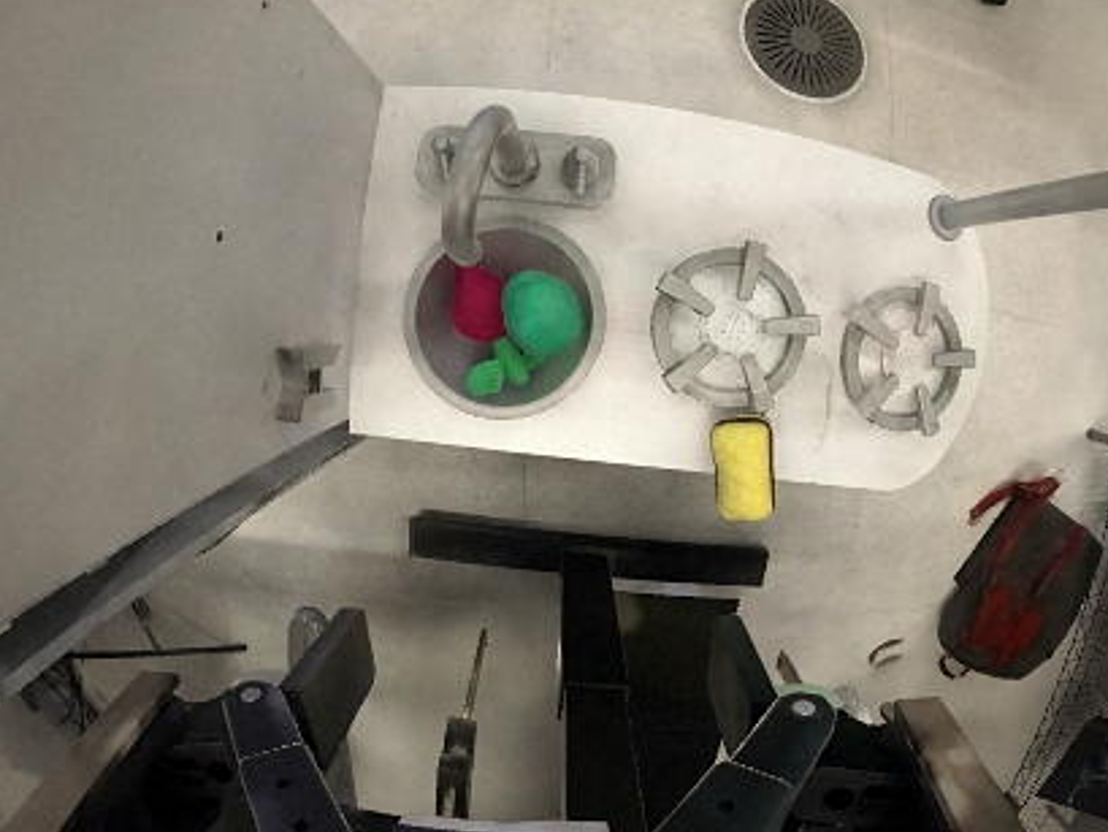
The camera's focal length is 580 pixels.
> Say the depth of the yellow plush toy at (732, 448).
Around 44.0 cm.
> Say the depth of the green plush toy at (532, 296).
Around 43.2 cm.
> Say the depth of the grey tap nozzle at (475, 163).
Around 27.9 cm.
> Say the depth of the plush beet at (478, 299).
Around 45.9 cm.
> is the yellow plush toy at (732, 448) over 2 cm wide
yes
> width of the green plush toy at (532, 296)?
That'd be about 6.1 cm.
